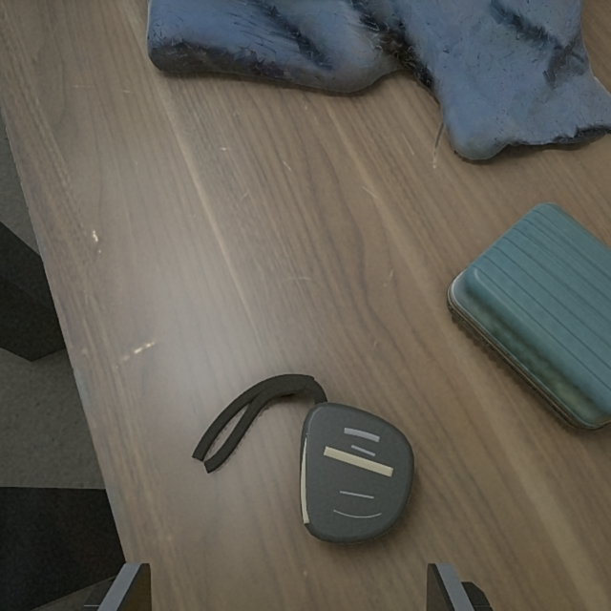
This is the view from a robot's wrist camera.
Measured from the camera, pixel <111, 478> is 12 inches away.
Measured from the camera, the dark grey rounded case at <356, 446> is 11 inches away.
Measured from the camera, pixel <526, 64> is 14 inches away.
